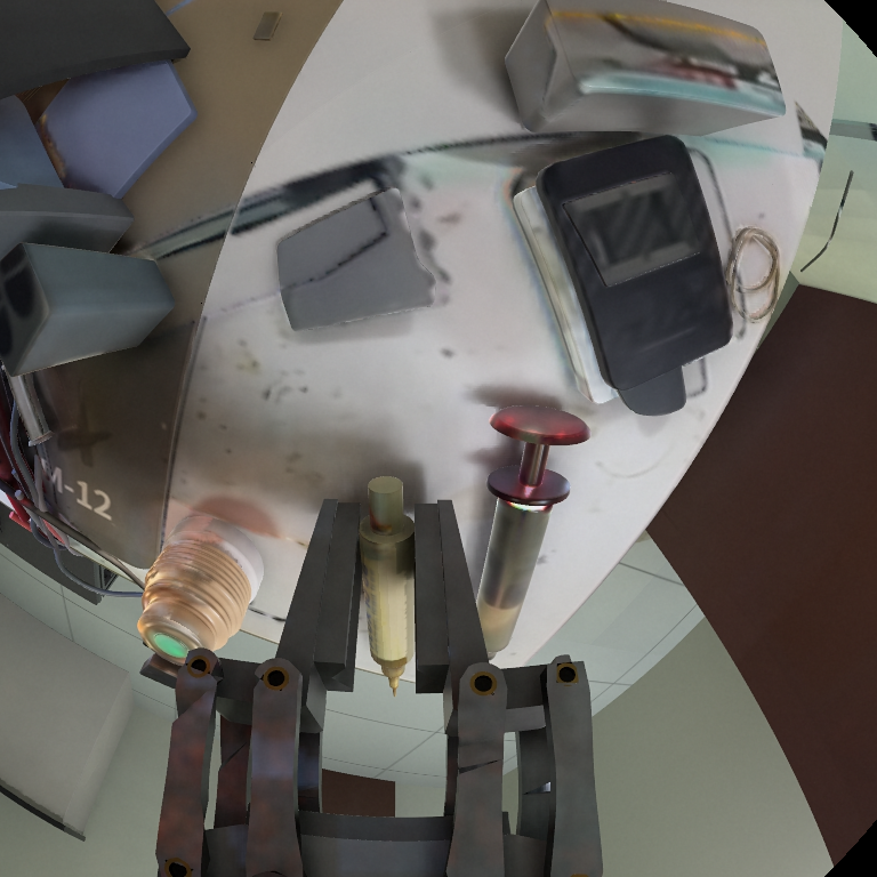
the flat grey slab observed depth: 0.115 m
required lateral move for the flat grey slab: Left
